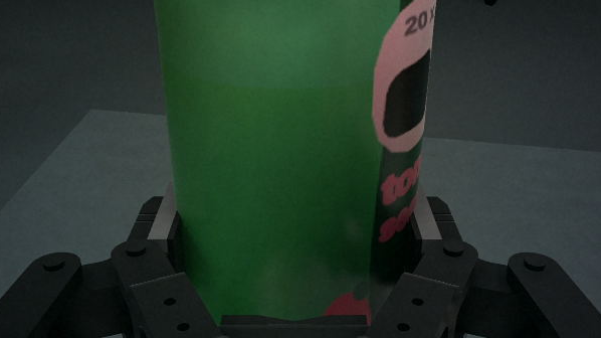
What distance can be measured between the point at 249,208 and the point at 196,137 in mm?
21

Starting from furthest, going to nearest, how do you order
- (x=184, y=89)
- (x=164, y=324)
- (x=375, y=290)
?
(x=375, y=290)
(x=184, y=89)
(x=164, y=324)

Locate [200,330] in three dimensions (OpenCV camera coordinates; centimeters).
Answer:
(-1.9, 3.1, 12.8)

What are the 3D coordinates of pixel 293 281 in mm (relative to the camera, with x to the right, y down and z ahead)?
(-2, 28, 168)

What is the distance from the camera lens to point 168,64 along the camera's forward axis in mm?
159

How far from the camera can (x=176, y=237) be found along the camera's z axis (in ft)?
0.573

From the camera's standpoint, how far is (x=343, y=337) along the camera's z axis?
0.135 m

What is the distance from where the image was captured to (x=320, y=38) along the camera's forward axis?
13.9cm

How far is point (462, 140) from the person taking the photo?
6.717 feet

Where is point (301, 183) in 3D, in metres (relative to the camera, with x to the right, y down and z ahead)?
(0.000, 0.003, 0.155)

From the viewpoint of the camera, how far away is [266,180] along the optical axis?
0.509 feet

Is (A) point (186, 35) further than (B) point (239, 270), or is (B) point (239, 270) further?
(B) point (239, 270)

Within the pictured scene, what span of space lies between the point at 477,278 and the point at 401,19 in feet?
0.211

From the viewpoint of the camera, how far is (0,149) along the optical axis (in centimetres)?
197.6

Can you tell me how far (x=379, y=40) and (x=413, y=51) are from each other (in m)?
0.013

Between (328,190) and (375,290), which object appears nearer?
(328,190)

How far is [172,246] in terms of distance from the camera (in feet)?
0.561

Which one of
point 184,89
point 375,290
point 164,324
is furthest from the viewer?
point 375,290

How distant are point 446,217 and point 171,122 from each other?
0.264 ft

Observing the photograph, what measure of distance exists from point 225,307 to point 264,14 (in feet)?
0.266

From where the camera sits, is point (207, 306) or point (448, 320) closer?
point (448, 320)

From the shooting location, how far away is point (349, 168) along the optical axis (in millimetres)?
156

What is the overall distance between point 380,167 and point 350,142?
1.2 centimetres
